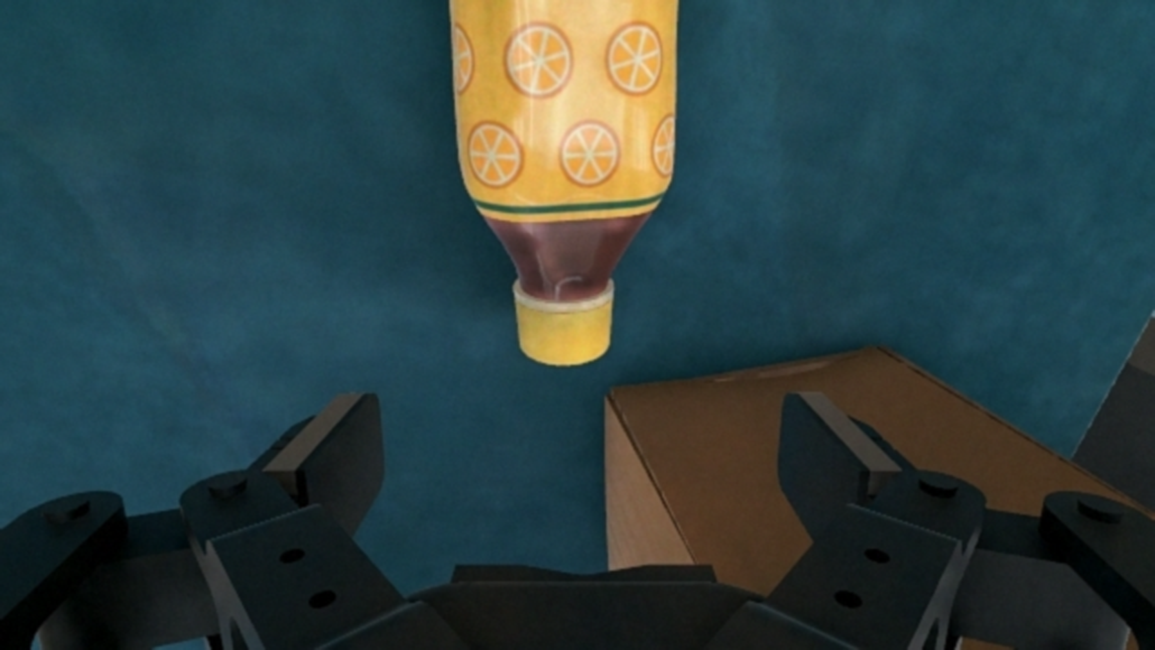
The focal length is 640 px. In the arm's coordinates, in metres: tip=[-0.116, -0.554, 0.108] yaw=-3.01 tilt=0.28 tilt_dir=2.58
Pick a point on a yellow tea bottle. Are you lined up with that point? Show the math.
Yellow tea bottle: pixel (535, 74)
Spot straight below the gripper: (540, 321)
Error right in the picture ≈ -0.002 m
Error up in the picture ≈ 0.070 m
Picture right, in the arm's axes = (cos(yaw), sin(yaw)) = (cos(-3.01), sin(-3.01)) = (-0.991, -0.131)
Picture up, in the arm's axes = (-sin(yaw), cos(yaw)) = (0.131, -0.991)
Move = error right × picture right + error up × picture up = -0.002 × (-0.991, -0.131) + 0.070 × (0.131, -0.991) = (0.011, -0.069) m
Target = tip + move = (-0.116, -0.554) + (0.011, -0.069) = (-0.105, -0.623) m
Length of the move = √(0.011² + (-0.069)²) = 0.070 m
Lined up (within 0.02 m)? 0.070 ≥ 0.02, so no
